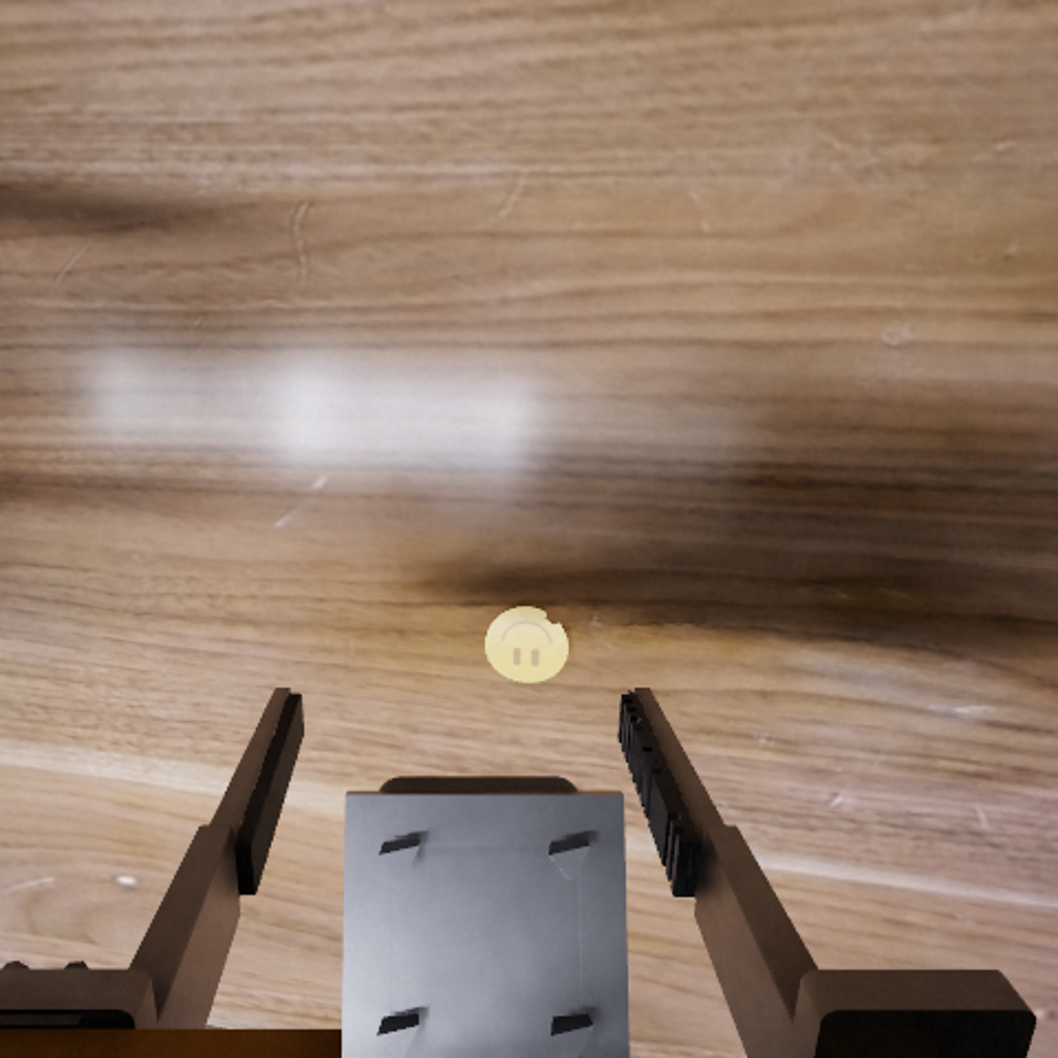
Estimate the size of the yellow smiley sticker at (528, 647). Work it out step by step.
Physical size ≈ 2.5 cm
Edges: (495, 619), (556, 671)
Size in pixels = sqrt((556 - 495)^2 + (671 - 619)^2) = 80 px
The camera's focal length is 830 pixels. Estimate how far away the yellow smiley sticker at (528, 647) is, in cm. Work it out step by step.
Depth = focal length * physical size / size in pixels = 830 * 2.5 / 80 = 25.9 cm
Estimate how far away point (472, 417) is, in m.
0.239
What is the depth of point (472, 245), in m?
0.226
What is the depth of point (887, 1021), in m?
0.100
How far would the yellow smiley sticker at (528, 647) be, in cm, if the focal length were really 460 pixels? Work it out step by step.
Depth = focal length * physical size / size in pixels = 460 * 2.5 / 80 = 14.4 cm
